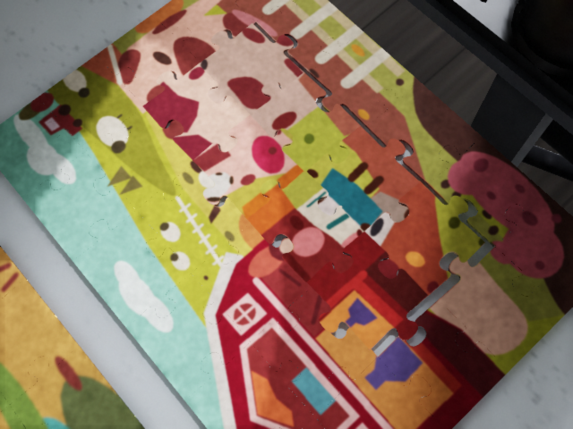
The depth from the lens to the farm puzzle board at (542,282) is 35 centimetres.
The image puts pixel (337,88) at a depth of 40 centimetres.
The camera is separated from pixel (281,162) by 38 centimetres.
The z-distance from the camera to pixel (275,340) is 35 centimetres.
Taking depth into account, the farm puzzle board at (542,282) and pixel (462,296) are 4 centimetres apart.
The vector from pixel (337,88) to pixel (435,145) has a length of 7 centimetres.
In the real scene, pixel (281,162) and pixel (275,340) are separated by 11 centimetres, point to point.
